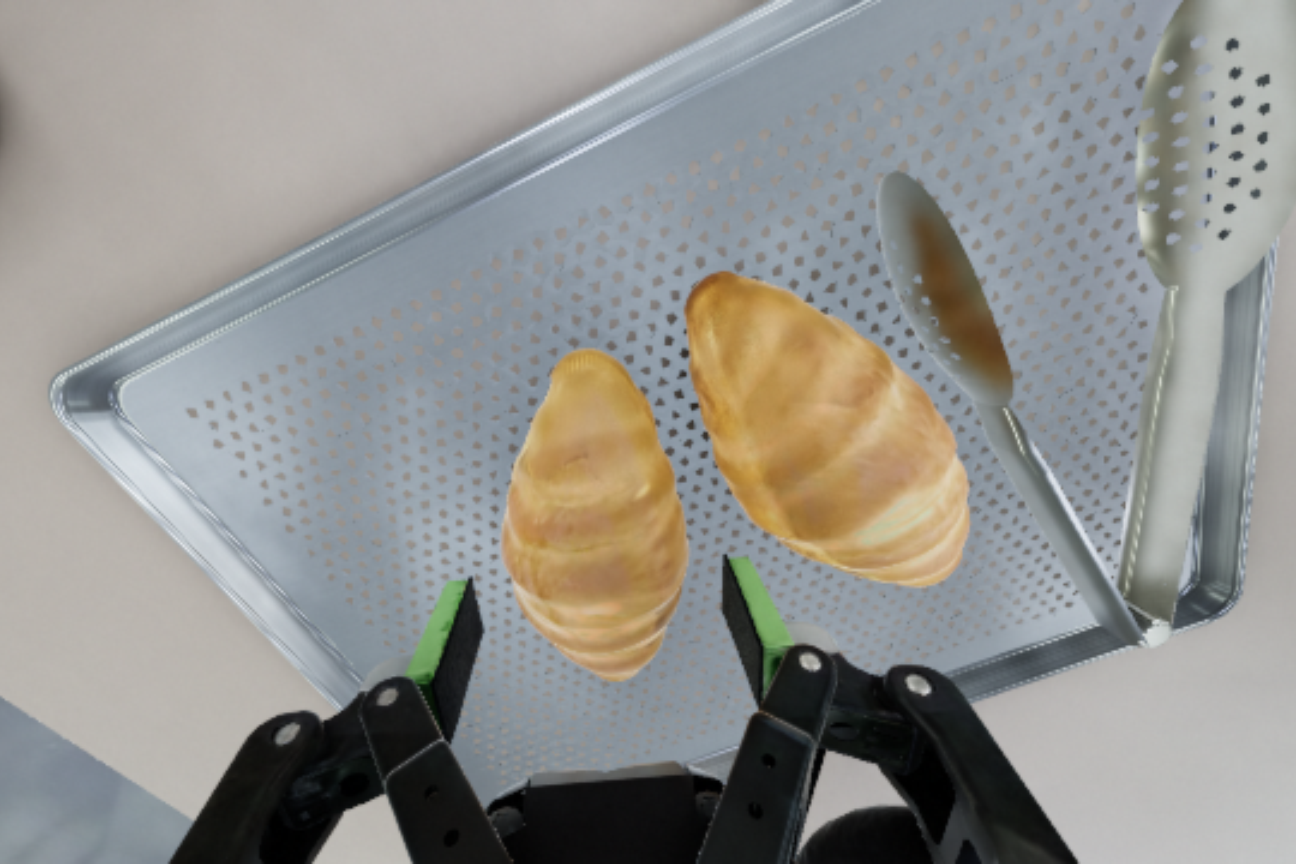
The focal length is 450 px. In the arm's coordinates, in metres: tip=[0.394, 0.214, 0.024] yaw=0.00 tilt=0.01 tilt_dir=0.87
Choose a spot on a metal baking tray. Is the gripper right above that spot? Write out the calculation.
Metal baking tray: pixel (474, 210)
Going straight down, the gripper lands at: (598, 521)
Error right in the picture ≈ -0.033 m
Error up in the picture ≈ 0.122 m
Picture right, in the arm's axes = (cos(yaw), sin(yaw)) = (cos(0.00), sin(0.00)) = (1.000, 0.000)
Picture up, in the arm's axes = (-sin(yaw), cos(yaw)) = (0.000, 1.000)
Move = error right × picture right + error up × picture up = -0.033 × (1.000, 0.000) + 0.122 × (0.000, 1.000) = (-0.033, 0.122) m
Goal = tip + move = (0.394, 0.214) + (-0.033, 0.122) = (0.361, 0.336) m
Distance to move = √((-0.033)² + 0.122²) = 0.126 m
Lined up (within 0.02 m)? 0.126 ≥ 0.02, so no
